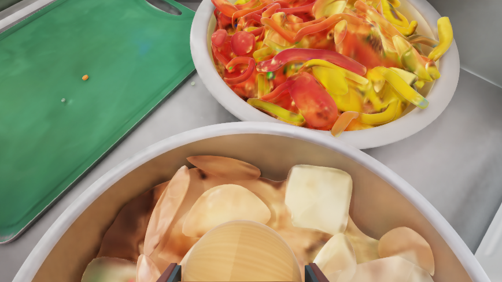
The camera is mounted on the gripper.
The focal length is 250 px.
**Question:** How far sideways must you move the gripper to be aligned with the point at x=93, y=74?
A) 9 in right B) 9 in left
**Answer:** B) 9 in left

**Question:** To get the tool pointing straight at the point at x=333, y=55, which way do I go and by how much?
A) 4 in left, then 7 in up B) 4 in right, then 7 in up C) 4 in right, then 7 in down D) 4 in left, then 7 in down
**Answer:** B) 4 in right, then 7 in up

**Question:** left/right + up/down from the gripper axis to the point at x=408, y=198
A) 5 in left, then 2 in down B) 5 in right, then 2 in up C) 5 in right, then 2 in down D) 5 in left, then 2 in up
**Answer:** B) 5 in right, then 2 in up

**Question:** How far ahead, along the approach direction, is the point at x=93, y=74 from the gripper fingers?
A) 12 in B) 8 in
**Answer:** B) 8 in

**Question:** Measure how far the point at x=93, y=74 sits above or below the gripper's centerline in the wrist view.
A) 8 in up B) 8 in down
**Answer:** A) 8 in up

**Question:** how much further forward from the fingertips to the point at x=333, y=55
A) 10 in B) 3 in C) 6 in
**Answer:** B) 3 in

